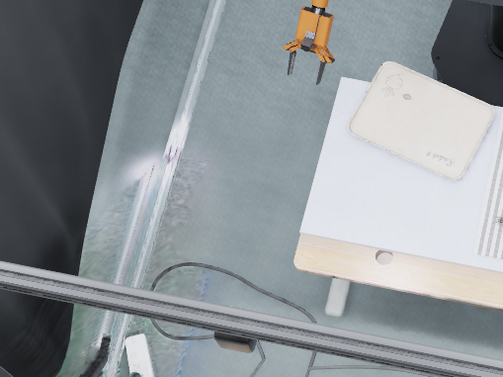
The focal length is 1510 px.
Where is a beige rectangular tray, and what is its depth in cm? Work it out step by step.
Pixel: (427, 122)
Opposite edges: (364, 93), (478, 145)
Apparent size = sqrt((478 - 364)^2 + (145 - 93)^2) = 125 px
Real size: about 37.4 cm
Depth = focal length * real size / apparent size = 1510 * 37.4 / 125 = 451.8 cm
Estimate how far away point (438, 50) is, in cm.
476.0
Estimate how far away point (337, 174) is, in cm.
438.6
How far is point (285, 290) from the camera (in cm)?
490.6
